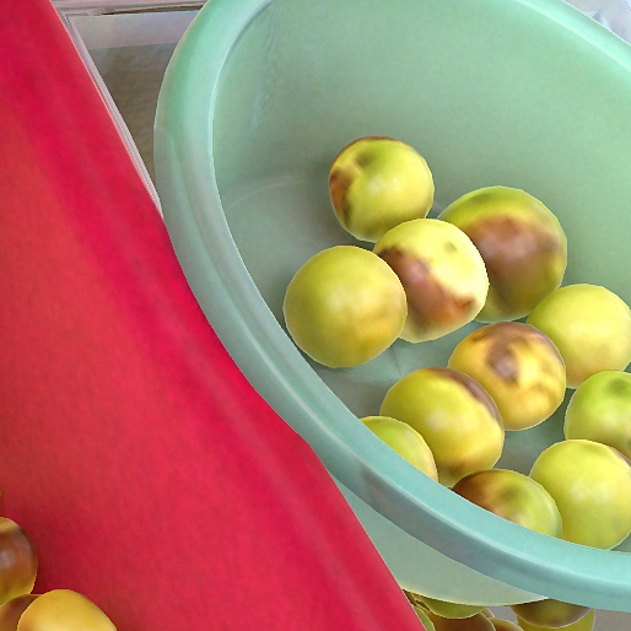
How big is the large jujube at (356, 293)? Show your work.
True size: about 4.3 cm
Opposite edges: (301, 349), (387, 264)
Size in the image = sqrt((387 - 301)^2 + (349 - 264)^2) = 121 px
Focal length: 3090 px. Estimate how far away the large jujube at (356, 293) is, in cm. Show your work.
Depth = focal length * true size / size in the image = 3090 * 4.3 / 121 = 109.8 cm
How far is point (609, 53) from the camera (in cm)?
117.1
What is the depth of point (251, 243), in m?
1.122
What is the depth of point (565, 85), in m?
1.175
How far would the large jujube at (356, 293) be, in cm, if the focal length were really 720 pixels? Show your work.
Depth = focal length * true size / size in the image = 720 * 4.3 / 121 = 25.6 cm
